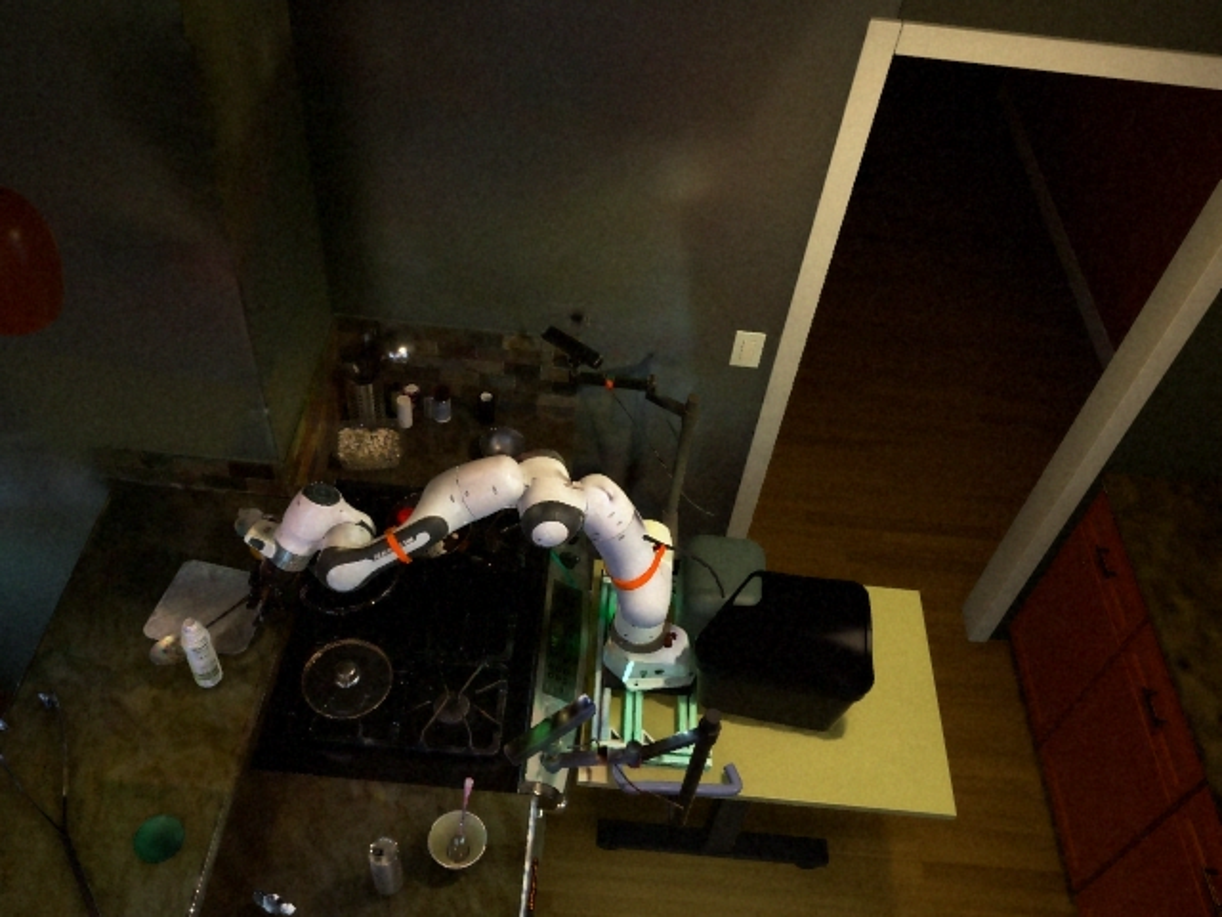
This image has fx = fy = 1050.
I'm trying to tell which is farther from the camera, the grate seen at [428, 623] or the small bowl seen at [474, 824].
The grate.
Measure the width of the glass lid seen at [335, 682] from the image.
0.19 m.
Give the depth of the glass lid seen at [335, 682] relative to the camera.
2.22 m.
